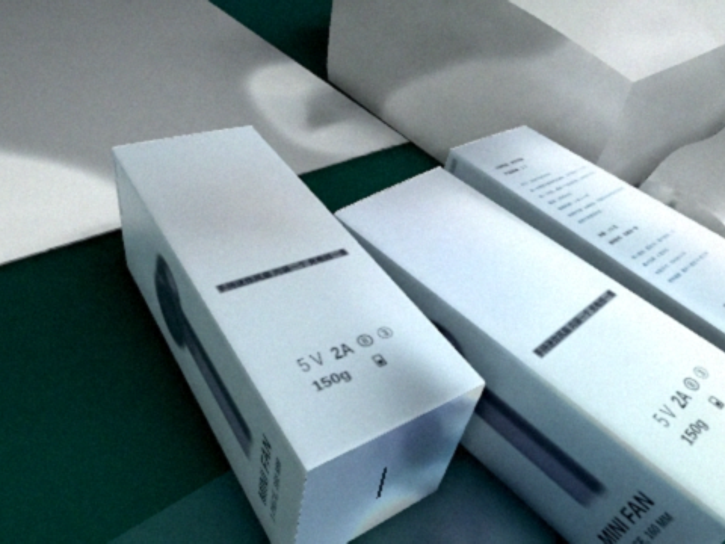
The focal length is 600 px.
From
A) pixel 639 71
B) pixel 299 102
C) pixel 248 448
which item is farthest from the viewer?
pixel 299 102

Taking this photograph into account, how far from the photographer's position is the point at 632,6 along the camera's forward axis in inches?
13.92

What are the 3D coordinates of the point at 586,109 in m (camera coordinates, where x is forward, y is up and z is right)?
(0.337, 0.092, 0.126)

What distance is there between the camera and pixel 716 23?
0.367 metres

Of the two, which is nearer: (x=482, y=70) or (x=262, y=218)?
(x=262, y=218)

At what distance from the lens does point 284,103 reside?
0.470 m

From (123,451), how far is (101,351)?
54 mm

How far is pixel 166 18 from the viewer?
560 millimetres

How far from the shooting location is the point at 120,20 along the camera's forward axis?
541mm

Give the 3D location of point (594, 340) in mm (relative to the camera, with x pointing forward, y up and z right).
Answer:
(220, -25, 85)

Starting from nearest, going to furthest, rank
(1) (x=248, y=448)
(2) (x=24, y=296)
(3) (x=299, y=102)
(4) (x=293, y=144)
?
(1) (x=248, y=448), (2) (x=24, y=296), (4) (x=293, y=144), (3) (x=299, y=102)

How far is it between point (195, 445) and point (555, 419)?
5.53 inches

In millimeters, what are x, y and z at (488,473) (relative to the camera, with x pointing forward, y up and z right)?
(254, -85, 53)

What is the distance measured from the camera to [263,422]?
18.4 centimetres

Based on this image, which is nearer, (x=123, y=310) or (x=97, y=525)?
(x=97, y=525)

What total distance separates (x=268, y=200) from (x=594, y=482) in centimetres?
16.5

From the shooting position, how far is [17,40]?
1.580 feet

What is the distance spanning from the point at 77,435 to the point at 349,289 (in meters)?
0.125

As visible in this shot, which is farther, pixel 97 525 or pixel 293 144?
pixel 293 144

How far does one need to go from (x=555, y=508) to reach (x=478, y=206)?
0.429ft

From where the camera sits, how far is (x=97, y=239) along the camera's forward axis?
0.325m

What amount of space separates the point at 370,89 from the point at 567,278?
0.283m

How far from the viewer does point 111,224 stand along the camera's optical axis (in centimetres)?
33.2
